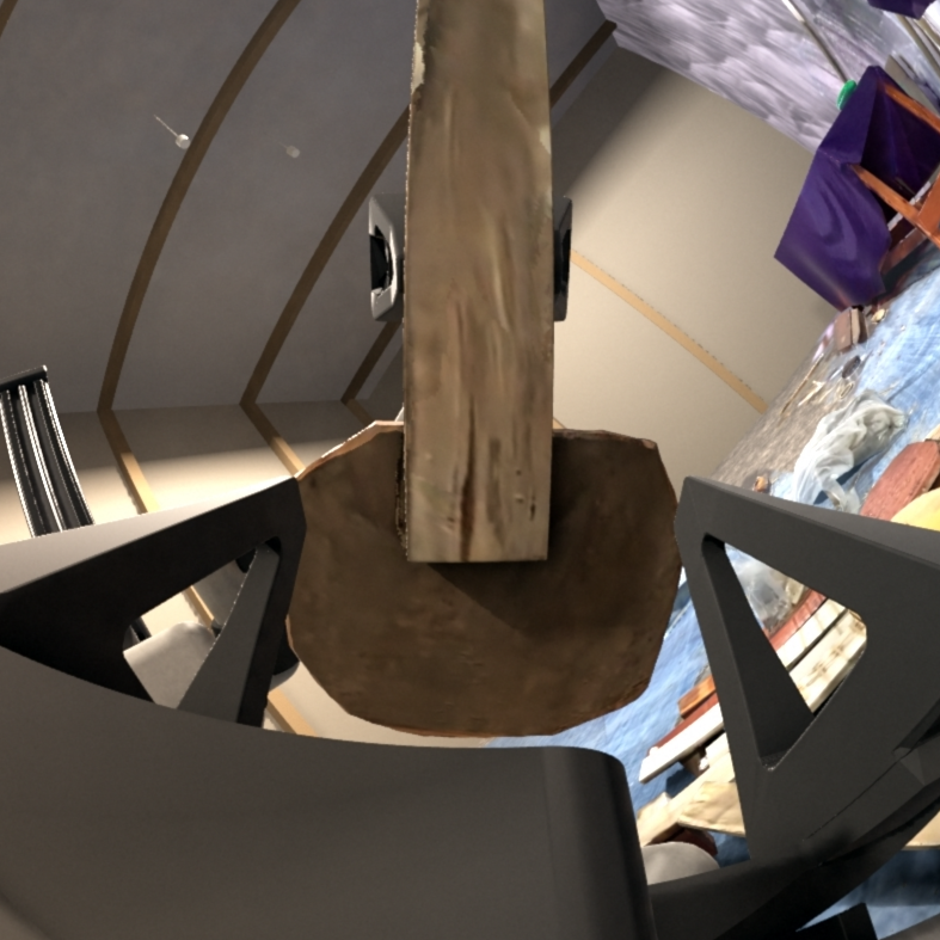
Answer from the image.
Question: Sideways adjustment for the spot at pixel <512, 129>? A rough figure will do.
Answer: right 1 centimetre

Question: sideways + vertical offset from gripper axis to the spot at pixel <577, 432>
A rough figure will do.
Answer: right 4 centimetres and down 3 centimetres

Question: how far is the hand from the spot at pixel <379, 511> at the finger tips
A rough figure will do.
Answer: about 11 centimetres

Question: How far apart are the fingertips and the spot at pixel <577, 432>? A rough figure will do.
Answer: about 11 centimetres

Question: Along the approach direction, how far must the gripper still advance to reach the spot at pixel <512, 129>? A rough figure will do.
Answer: about 11 centimetres

